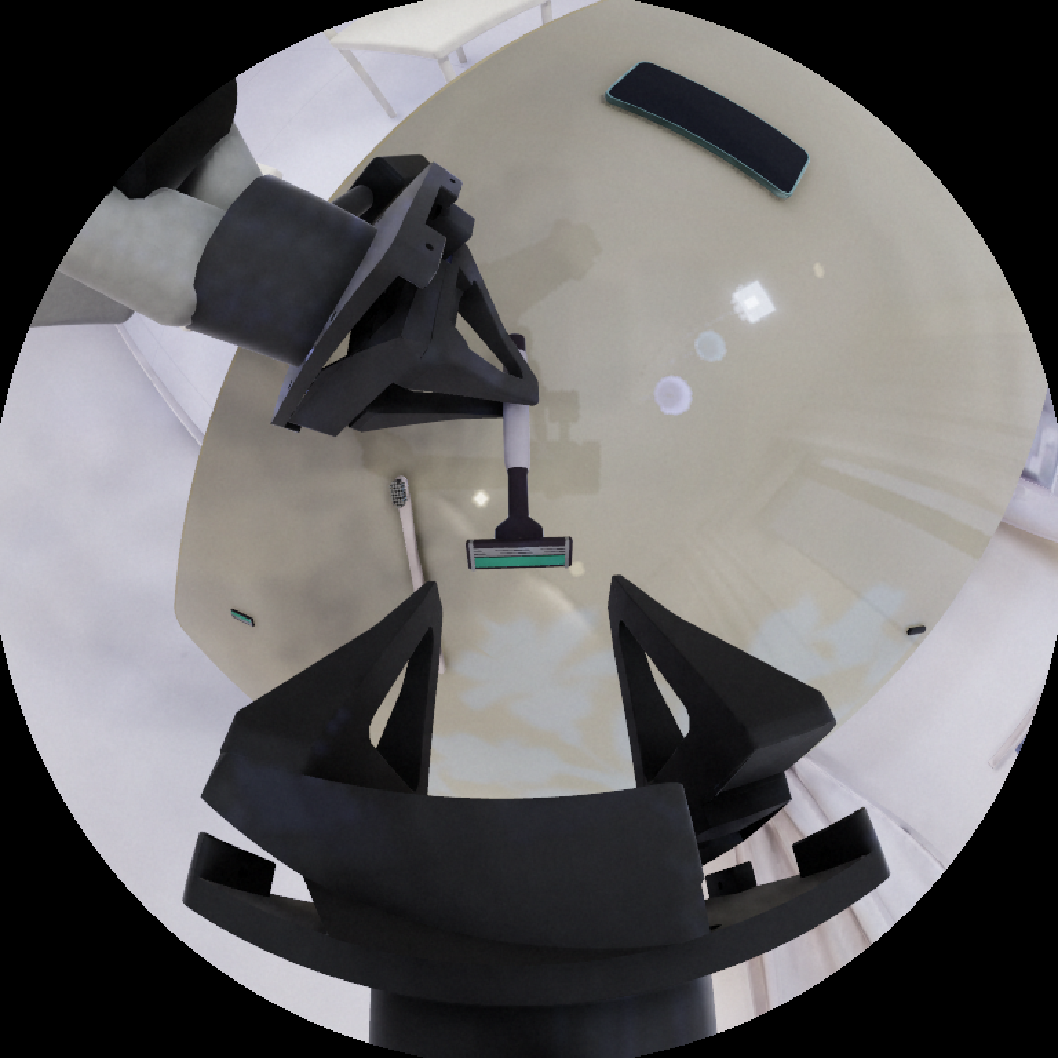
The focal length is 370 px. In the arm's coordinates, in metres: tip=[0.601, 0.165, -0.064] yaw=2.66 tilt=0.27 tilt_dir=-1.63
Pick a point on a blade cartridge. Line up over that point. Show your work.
Blade cartridge: pixel (509, 551)
Going straight down, the gripper lands at: (530, 567)
Error right in the image: about -0.007 m
Error up in the image: about 0.007 m
Image right, in the arm's axes = (cos(yaw), sin(yaw)) = (cos(2.66), sin(2.66)) = (-0.886, 0.463)
Image up, in the arm's axes = (-sin(yaw), cos(yaw)) = (-0.463, -0.886)
Move = error right * image right + error up * image up = -0.007 * (-0.886, 0.463) + 0.007 * (-0.463, -0.886) = (0.003, -0.009) m
Target = tip + move = (0.601, 0.165) + (0.003, -0.009) = (0.604, 0.156) m
Distance to move = sqrt(0.003^2 + (-0.009)^2) = 0.009 m
Lined up to begin with (within 0.02 m)? 0.009 < 0.02, so yes
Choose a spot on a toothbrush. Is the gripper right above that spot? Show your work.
Toothbrush: pixel (398, 500)
Going straight down, the gripper lands at: (530, 567)
Error right in the image: about -0.103 m
Error up in the image: about -0.002 m
Image right, in the arm's axes = (cos(yaw), sin(yaw)) = (cos(2.66), sin(2.66)) = (-0.886, 0.463)
Image up, in the arm's axes = (-sin(yaw), cos(yaw)) = (-0.463, -0.886)
Move = error right * image right + error up * image up = -0.103 * (-0.886, 0.463) + (-0.002) * (-0.463, -0.886) = (0.092, -0.046) m
Target = tip + move = (0.601, 0.165) + (0.092, -0.046) = (0.693, 0.119) m
Distance to move = sqrt(0.092^2 + (-0.046)^2) = 0.103 m
Lined up (within 0.02 m)? 0.103 >= 0.02, so no
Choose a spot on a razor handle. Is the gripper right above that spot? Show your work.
Razor handle: pixel (513, 418)
Going straight down, the gripper lands at: (530, 567)
Error right in the image: about -0.010 m
Error up in the image: about 0.053 m
Image right, in the arm's axes = (cos(yaw), sin(yaw)) = (cos(2.66), sin(2.66)) = (-0.886, 0.463)
Image up, in the arm's axes = (-sin(yaw), cos(yaw)) = (-0.463, -0.886)
Move = error right * image right + error up * image up = -0.010 * (-0.886, 0.463) + 0.053 * (-0.463, -0.886) = (-0.016, -0.052) m
Target = tip + move = (0.601, 0.165) + (-0.016, -0.052) = (0.585, 0.113) m
Distance to move = sqrt((-0.016)^2 + (-0.052)^2) = 0.054 m
Lined up (within 0.02 m)? 0.054 >= 0.02, so no
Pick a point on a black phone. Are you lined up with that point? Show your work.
Black phone: pixel (769, 185)
Going straight down, the gripper lands at: (530, 567)
Error right in the image: about 0.182 m
Error up in the image: about 0.254 m
Image right, in the arm's axes = (cos(yaw), sin(yaw)) = (cos(2.66), sin(2.66)) = (-0.886, 0.463)
Image up, in the arm's axes = (-sin(yaw), cos(yaw)) = (-0.463, -0.886)
Move = error right * image right + error up * image up = 0.182 * (-0.886, 0.463) + 0.254 * (-0.463, -0.886) = (-0.279, -0.141) m
Target = tip + move = (0.601, 0.165) + (-0.279, -0.141) = (0.322, 0.024) m
Distance to move = sqrt((-0.279)^2 + (-0.141)^2) = 0.313 m
Lined up (within 0.02 m)? 0.313 >= 0.02, so no
